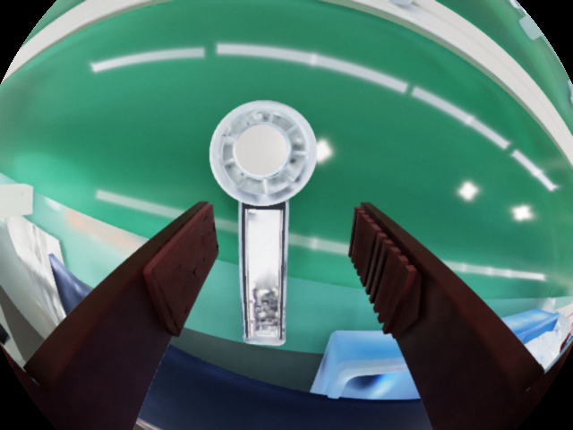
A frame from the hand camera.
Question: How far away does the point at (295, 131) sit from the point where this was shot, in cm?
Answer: 10.8 centimeters.

